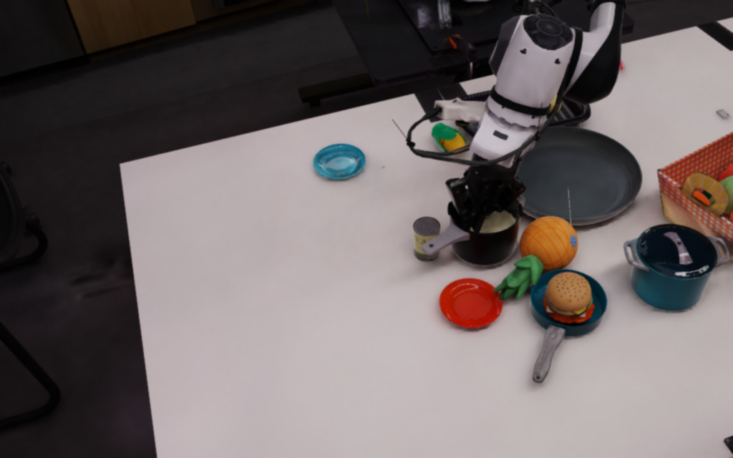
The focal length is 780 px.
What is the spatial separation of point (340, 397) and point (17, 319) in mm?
1511

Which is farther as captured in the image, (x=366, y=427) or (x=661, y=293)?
(x=661, y=293)

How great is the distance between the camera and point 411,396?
109.8cm

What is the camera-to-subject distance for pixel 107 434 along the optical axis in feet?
6.455

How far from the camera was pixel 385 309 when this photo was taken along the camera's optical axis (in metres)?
1.212

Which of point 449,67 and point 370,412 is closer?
point 370,412

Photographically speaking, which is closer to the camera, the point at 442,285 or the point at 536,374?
the point at 536,374

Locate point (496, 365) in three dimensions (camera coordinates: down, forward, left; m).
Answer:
(0.198, 1.126, -0.188)

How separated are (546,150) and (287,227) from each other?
50.3 centimetres

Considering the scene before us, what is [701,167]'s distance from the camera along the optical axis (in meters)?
1.300

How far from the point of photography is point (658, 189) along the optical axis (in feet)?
4.466

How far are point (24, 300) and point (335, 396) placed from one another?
60.87 inches

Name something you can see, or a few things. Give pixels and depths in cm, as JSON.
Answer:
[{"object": "orange plush toy", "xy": [548, 251], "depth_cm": 118.8}, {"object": "teal pot", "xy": [670, 295], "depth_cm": 114.0}, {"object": "black pot", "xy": [500, 251], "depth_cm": 122.5}, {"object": "small blue plate", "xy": [340, 157], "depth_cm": 147.7}, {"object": "red round dish", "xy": [471, 303], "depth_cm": 120.6}, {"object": "toy hamburger", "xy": [560, 299], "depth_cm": 112.7}]

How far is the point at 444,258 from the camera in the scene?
1280 mm

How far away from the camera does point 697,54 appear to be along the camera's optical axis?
5.400ft

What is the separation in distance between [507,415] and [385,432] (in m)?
0.170

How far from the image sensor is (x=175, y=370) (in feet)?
3.796

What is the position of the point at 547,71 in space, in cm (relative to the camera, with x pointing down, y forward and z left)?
(-20.7, 102.6, -23.9)
